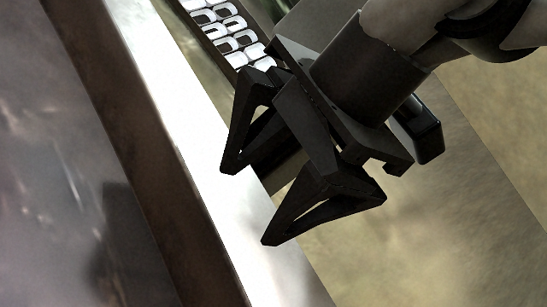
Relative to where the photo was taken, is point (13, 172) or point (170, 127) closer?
point (13, 172)

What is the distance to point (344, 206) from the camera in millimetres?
410

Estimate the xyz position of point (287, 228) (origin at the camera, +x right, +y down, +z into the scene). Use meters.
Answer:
(0.009, 0.048, 0.418)

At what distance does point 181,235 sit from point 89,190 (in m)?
0.07

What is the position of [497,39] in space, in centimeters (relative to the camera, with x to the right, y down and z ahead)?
(11.3, -5.8, 33.2)

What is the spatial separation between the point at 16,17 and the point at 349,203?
308 millimetres

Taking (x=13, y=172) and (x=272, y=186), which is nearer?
(x=13, y=172)

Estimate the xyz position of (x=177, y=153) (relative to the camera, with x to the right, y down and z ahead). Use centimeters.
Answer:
(-7.0, 0.0, 47.6)

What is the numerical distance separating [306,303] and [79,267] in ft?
1.71

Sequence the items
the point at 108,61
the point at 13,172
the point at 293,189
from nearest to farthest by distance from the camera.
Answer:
the point at 293,189
the point at 13,172
the point at 108,61

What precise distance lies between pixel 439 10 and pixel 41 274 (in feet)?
0.94

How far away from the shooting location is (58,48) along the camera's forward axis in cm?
53.1

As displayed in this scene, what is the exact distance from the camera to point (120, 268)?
1.500ft

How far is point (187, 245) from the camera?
471mm

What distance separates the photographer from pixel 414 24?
0.34m

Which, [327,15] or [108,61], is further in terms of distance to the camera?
[327,15]

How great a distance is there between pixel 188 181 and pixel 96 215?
0.228 ft

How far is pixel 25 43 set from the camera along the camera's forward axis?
511mm

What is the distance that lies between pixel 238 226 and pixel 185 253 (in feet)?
1.42

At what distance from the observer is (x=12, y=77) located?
48.5 centimetres

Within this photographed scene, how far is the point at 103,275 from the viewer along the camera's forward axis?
1.463 feet

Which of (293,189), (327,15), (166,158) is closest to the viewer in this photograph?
(293,189)

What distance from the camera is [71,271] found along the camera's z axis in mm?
431
